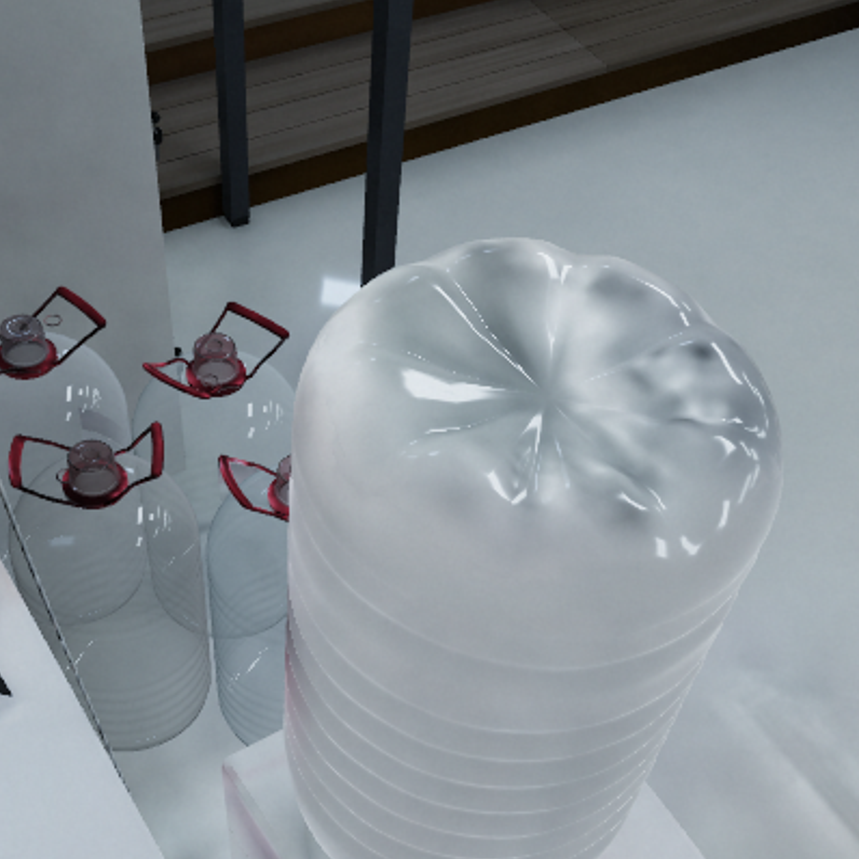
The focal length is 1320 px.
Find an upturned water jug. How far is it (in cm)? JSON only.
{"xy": [568, 480], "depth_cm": 60.4}
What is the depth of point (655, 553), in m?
0.59
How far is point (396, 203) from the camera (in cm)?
221.7
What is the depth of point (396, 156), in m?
2.14
